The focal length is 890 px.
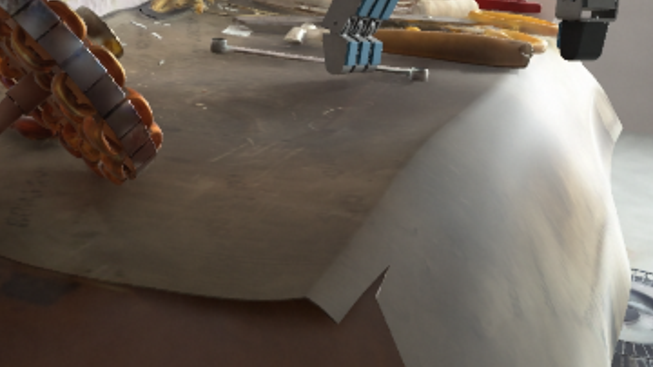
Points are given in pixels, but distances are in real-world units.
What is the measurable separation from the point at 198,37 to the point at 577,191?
0.381m

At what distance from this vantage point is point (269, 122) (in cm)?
60.2

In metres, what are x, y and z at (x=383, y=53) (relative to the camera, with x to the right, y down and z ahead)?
(0.056, -0.127, 0.872)

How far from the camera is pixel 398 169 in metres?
0.487

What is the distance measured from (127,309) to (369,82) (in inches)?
16.81

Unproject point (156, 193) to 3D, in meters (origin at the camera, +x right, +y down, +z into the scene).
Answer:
(-0.086, 0.005, 0.448)

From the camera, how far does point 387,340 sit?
0.330m

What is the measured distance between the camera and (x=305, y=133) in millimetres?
580

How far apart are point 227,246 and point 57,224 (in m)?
0.081

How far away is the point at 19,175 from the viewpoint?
45.5 cm

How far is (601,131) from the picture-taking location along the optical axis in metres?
1.116

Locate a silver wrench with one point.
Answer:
(218,44)

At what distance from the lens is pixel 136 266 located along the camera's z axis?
1.201ft

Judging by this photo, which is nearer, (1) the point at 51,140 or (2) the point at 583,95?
(1) the point at 51,140

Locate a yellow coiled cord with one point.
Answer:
(171, 0)

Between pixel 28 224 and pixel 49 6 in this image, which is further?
pixel 28 224

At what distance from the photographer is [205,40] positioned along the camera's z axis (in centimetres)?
84.2

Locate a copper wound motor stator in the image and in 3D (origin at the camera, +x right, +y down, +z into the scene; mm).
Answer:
(55, 44), at (-114, -58, 366)

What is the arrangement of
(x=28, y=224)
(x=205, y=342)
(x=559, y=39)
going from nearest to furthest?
(x=205, y=342) < (x=28, y=224) < (x=559, y=39)

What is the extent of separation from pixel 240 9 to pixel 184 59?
0.739ft
